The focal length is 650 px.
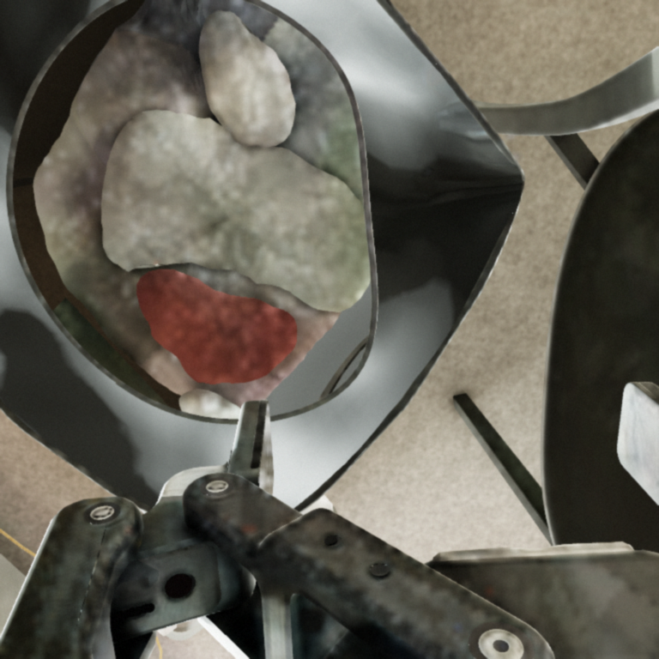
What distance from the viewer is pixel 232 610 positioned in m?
0.115

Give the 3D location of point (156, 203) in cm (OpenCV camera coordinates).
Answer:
(-14.4, -10.4, 53.8)

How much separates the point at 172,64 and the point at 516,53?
0.549 meters

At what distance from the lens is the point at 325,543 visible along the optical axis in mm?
89

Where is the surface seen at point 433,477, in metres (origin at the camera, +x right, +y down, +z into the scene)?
(0.171, 0.243, 1.062)

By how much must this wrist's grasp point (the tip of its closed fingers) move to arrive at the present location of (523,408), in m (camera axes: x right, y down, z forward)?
(0.283, 0.106, 0.864)

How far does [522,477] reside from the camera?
0.752 meters

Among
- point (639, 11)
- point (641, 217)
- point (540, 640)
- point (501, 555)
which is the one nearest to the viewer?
point (540, 640)

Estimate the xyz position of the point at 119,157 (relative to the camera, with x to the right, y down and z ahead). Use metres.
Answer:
(-0.167, -0.137, 0.517)

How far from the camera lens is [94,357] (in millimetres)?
586

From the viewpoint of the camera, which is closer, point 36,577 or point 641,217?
point 36,577

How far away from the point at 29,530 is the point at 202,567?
1084mm

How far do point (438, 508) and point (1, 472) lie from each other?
70.4 cm

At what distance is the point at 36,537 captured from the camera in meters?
1.052

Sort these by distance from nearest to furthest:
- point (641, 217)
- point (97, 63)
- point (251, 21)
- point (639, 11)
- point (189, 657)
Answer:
point (641, 217) < point (97, 63) < point (251, 21) < point (639, 11) < point (189, 657)

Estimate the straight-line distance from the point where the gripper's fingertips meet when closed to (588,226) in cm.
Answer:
38.0

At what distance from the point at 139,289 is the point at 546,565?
48.1 cm

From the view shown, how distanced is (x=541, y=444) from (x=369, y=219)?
0.979ft

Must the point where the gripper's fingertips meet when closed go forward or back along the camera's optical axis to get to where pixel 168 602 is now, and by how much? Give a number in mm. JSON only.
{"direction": "back", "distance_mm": 64}

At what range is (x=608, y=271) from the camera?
50.0 centimetres

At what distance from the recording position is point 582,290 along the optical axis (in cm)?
50.6

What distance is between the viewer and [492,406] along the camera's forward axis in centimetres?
103.2

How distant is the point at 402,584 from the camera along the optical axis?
8.1 cm

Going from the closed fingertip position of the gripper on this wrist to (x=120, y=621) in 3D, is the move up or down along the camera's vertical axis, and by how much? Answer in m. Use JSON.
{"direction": "down", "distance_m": 0.027}

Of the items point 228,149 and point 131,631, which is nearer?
point 131,631

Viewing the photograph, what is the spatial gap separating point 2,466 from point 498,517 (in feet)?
2.646
